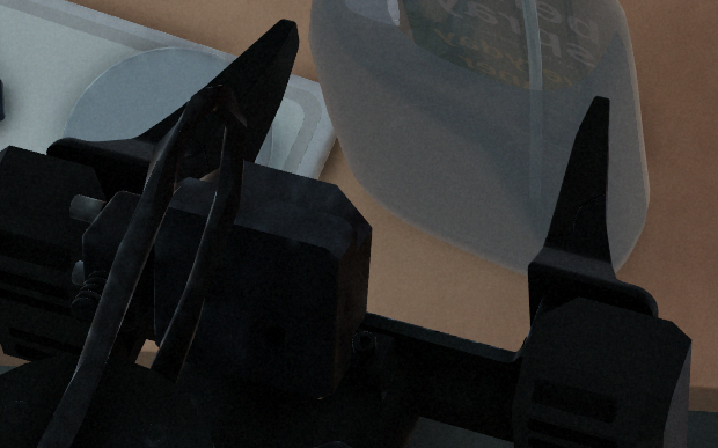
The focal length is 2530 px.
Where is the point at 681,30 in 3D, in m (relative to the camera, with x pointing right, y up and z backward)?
(0.112, 0.067, -0.873)

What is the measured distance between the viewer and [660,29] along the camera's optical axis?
0.87 m

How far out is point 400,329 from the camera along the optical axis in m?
0.58

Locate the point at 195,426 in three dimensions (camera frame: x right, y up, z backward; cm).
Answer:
(-3.0, -3.8, -47.3)

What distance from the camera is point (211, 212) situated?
0.50 meters

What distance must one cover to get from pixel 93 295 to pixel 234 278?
0.03 metres

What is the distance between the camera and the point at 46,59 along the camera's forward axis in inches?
35.31

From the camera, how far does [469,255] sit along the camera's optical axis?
0.85 meters

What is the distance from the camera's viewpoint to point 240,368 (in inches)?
21.57

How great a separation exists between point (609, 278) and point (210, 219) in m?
0.11

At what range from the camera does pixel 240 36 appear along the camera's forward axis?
900 millimetres

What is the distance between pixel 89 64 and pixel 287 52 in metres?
0.26

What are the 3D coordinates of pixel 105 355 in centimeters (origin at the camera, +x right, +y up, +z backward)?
(-4.7, -2.4, -46.8)

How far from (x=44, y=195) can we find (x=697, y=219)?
31.3 centimetres

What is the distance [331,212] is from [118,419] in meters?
0.08

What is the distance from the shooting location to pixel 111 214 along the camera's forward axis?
0.54 meters

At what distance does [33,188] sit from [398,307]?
272 millimetres

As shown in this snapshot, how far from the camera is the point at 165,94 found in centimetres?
86.9
